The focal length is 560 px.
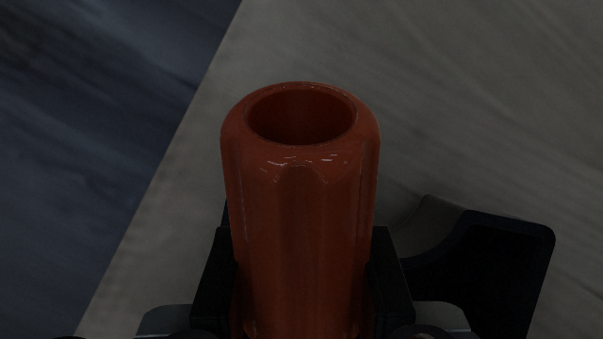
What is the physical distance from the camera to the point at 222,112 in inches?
8.38

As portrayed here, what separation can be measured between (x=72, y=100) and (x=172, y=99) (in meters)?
0.19

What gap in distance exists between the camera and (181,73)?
41.44 inches

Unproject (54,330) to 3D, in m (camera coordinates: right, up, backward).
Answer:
(-0.509, -0.332, -1.160)

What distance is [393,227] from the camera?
0.22 metres

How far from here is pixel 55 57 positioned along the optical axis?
1.05 m

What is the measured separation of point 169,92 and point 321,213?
1.01 meters

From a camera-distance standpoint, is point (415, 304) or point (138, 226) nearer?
point (415, 304)

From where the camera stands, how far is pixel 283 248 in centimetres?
10.3

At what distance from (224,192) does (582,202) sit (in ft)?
0.46

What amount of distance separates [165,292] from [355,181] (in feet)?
0.51

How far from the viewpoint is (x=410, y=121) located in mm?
214

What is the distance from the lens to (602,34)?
0.680 ft

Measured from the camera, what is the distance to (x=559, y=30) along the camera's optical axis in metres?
0.21

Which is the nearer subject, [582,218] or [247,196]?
[247,196]

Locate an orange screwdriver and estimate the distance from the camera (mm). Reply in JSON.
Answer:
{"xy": [307, 155], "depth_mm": 92}

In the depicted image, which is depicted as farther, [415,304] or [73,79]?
[73,79]

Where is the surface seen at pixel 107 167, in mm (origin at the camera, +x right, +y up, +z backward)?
(-374, 5, -1089)
